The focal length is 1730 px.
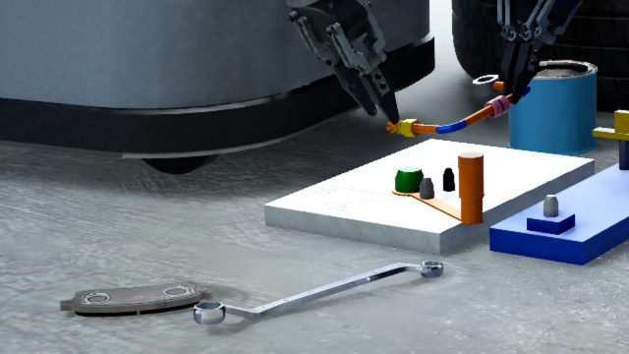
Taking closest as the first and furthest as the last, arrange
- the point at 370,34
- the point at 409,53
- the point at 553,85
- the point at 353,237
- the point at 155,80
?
the point at 370,34, the point at 353,237, the point at 155,80, the point at 553,85, the point at 409,53

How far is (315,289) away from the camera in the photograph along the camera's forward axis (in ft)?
4.767

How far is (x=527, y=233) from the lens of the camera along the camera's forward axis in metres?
1.544

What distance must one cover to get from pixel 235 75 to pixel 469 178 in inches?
11.95

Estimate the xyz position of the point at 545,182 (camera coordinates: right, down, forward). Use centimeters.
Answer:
(22.8, 0.5, 171.1)

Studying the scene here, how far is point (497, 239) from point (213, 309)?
30.8 centimetres

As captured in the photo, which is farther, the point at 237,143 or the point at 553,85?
the point at 553,85

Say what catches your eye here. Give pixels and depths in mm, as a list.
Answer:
- pipe bender [385,209]: 1639 mm
- pink grommet [503,101]: 1706 mm
- nut [409,123]: 1710 mm
- silver ring spanner [213,316]: 1382 mm

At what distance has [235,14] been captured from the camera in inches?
68.23

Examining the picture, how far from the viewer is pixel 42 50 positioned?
177.4 cm

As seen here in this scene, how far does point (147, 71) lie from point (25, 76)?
0.148 m

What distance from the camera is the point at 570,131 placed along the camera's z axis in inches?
74.47

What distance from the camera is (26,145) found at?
1.819m

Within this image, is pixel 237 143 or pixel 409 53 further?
pixel 409 53

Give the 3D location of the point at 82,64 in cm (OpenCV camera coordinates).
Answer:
(-23.5, -11.4, 175.3)

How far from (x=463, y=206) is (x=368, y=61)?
0.594 feet

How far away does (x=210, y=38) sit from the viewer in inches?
68.05

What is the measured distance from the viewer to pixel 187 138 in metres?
1.742
